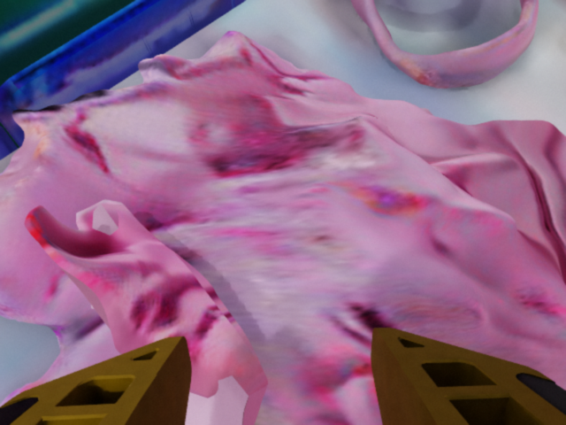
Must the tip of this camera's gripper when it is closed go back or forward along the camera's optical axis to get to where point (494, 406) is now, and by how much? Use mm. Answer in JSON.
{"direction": "back", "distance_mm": 35}

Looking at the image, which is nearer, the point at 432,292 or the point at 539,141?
the point at 432,292

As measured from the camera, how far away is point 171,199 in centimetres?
22.5

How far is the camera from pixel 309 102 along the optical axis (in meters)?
0.23

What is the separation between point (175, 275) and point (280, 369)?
0.07m

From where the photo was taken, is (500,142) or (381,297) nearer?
(381,297)

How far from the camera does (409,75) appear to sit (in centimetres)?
27.7

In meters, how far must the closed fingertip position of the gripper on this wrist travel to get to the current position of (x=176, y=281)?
0.07

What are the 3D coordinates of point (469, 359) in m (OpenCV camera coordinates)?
(0.039, 0.031, 0.070)

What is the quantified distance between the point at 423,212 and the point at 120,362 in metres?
0.14

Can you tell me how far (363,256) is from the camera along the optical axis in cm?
15.1

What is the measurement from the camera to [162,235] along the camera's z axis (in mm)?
223

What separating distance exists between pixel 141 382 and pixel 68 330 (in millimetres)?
185

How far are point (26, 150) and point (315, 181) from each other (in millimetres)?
204

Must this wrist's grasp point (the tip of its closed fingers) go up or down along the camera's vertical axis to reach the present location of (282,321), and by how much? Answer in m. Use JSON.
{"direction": "down", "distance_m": 0.019}

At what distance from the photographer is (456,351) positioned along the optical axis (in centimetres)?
7.4

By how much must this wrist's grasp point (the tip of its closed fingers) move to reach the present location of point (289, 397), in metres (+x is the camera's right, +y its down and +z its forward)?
(0.004, 0.049, 0.063)

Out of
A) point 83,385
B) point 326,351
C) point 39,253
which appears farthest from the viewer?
point 39,253

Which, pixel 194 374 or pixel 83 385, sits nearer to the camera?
pixel 83 385

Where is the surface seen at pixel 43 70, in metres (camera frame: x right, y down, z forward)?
(-0.243, -0.144, 0.345)

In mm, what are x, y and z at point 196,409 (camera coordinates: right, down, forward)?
(-35, 80, 139)

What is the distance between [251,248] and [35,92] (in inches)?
12.94

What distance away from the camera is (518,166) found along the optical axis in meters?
0.18

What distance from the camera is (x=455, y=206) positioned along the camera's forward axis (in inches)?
6.17

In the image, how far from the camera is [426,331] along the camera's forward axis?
6.09 inches

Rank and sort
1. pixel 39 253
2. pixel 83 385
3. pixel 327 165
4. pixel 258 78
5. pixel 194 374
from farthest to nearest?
pixel 258 78
pixel 39 253
pixel 327 165
pixel 194 374
pixel 83 385

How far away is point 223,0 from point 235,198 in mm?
356
